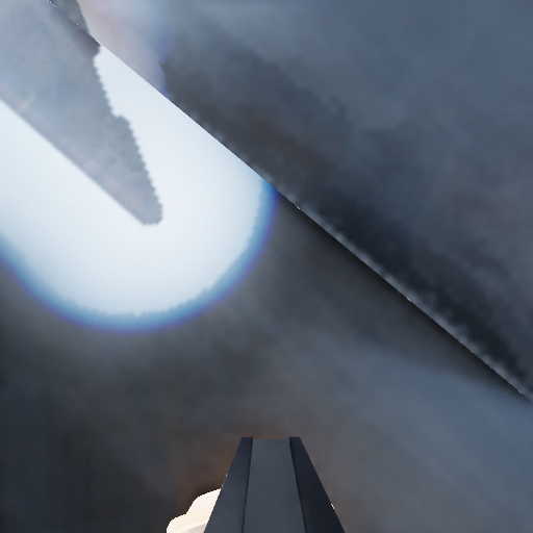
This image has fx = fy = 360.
Q1. Which way and how far, horizontally and vertically, to line the fingers up with pixel (216,236) in centimetres? Roughly is fine.
A1. 3 cm left and 10 cm up

Q2. To aim at pixel (49,314), must I shift up or down in what my camera sees?
A2. up

Q3. To grab pixel (391,237), do I steer left or right?
A3. right

Q4. What vertical correction in the tool frame aligns the tool tip with pixel (391,237) in centimetres? Roughly is fine.
A4. 9 cm up

Q5. How far is it, along the gripper's heading, from the fingertips to pixel (49,314) in centimetres? Roughly is fine.
A5. 7 cm

Q6. Which way, and how far, should the hand shift sideways to be centered on pixel (49,314) in centimetres? Roughly is fine.
A6. 13 cm left

Q7. Depth reading at pixel (216,236) in centimetres? Roughly is fine.
A7. 21 cm

